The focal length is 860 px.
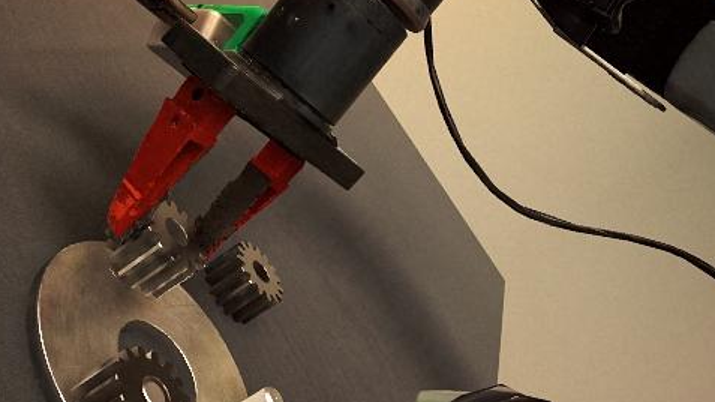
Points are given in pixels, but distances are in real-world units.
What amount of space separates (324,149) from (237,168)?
0.248 meters

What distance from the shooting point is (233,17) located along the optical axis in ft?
1.409

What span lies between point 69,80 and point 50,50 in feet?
0.067

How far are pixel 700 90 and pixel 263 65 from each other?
34.2cm

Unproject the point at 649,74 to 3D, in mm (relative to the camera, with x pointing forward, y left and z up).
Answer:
(596, -202, 87)

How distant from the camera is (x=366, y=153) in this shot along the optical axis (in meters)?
1.025

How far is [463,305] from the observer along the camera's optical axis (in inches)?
39.95

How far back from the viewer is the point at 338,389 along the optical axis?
1.867ft

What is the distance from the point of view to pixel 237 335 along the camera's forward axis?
49.3 cm

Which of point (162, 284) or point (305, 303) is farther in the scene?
point (305, 303)

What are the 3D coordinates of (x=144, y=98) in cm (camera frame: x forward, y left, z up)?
(57.0, 14.0, 6.7)

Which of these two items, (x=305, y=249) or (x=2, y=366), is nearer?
(x=2, y=366)

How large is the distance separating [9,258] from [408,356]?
1.415 ft

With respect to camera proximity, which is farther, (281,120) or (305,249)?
(305,249)

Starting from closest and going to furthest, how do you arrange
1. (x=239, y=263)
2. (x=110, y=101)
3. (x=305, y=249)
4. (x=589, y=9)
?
(x=239, y=263) < (x=110, y=101) < (x=589, y=9) < (x=305, y=249)

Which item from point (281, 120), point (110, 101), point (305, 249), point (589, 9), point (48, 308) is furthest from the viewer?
point (305, 249)

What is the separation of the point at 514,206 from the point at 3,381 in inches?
15.13

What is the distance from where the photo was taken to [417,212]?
1.084m

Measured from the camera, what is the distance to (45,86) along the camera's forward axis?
0.468 meters

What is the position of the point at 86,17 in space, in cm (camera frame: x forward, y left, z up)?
(56.4, 17.6, 11.9)

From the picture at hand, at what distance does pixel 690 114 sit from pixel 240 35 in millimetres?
334

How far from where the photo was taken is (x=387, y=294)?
78.1cm

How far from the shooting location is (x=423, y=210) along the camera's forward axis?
1120mm
